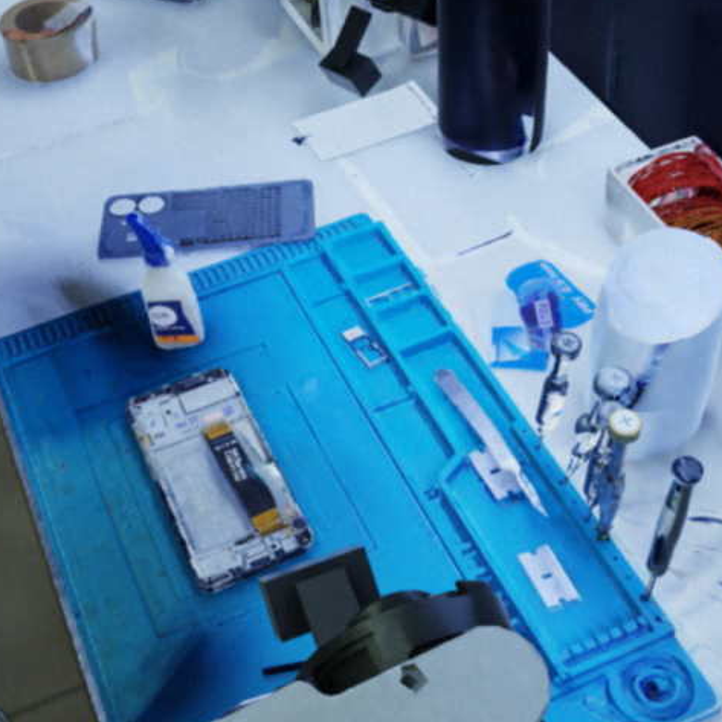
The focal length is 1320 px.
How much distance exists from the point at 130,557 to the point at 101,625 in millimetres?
48

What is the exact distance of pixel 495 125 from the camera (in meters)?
0.995

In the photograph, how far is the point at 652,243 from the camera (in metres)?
0.778

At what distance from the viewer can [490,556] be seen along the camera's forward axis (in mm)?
769

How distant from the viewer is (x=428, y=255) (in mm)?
963

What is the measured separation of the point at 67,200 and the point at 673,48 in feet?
1.569

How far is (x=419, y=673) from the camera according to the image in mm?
343

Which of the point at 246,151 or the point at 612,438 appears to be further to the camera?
the point at 246,151

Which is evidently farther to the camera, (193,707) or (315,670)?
(193,707)

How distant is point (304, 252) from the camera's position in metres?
0.970

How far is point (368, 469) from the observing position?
83.1 cm

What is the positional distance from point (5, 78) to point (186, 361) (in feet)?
1.349

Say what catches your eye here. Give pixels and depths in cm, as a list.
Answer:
- phone back cover (199, 208): 101.5 cm
- brown tape roll (41, 29): 118.0 cm
- black thermos bottle (470, 16): 92.8 cm

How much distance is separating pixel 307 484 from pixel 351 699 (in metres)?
0.498

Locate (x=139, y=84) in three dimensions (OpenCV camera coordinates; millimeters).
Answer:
(-194, -242, 1138)

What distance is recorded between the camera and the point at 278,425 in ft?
2.828

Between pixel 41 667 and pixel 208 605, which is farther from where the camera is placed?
pixel 41 667

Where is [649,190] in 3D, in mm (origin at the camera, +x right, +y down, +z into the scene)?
(203, -120, 926)
